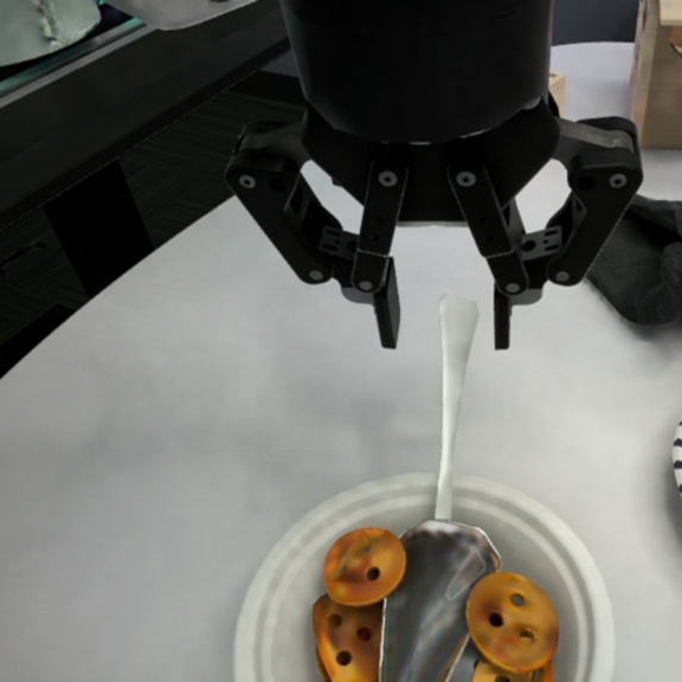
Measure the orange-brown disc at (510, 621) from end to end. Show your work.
Actual span ≈ 4.0 cm
Edge pixels: (474, 585), (549, 659)
Apparent span = √((549 - 474)² + (659 - 585)²) = 105 px
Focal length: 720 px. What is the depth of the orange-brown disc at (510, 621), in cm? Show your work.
Depth = focal length · actual span / apparent span = 720 · 4.0 / 105 = 27.4 cm
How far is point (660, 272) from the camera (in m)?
0.474
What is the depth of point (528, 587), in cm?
30.3
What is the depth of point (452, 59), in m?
0.178
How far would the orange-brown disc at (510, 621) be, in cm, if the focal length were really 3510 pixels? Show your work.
Depth = focal length · actual span / apparent span = 3510 · 4.0 / 105 = 133.7 cm
